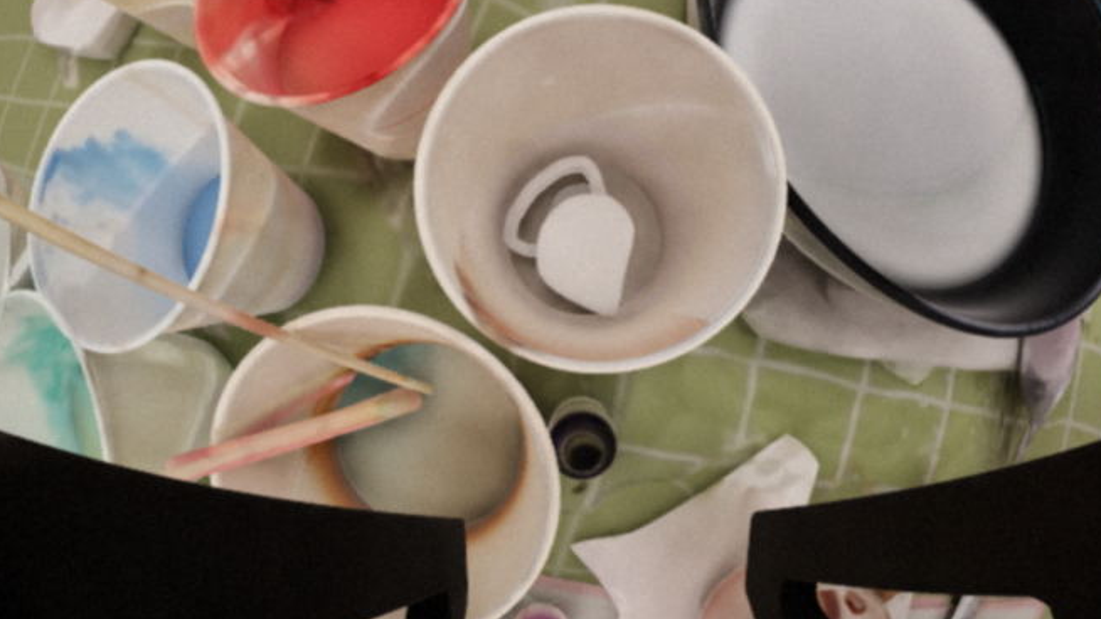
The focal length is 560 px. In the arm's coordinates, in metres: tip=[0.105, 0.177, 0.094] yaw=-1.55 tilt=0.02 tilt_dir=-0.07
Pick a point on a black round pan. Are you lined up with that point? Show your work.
Black round pan: at (1004, 110)
Going straight down, the gripper lands at: (589, 470)
Error right in the image ≈ 0.176 m
Error up in the image ≈ 0.121 m
Image right, in the arm's axes = (cos(yaw), sin(yaw)) = (cos(-1.55), sin(-1.55)) = (0.021, -1.000)
Image up, in the arm's axes = (-sin(yaw), cos(yaw)) = (1.000, 0.021)
Move = error right * image right + error up * image up = 0.176 * (0.021, -1.000) + 0.121 * (1.000, 0.021) = (0.125, -0.173) m
Target = tip + move = (0.105, 0.177) + (0.125, -0.173) = (0.230, 0.004) m
Distance to move = sqrt(0.125^2 + (-0.173)^2) = 0.213 m
Lined up (within 0.02 m)? 0.213 >= 0.02, so no
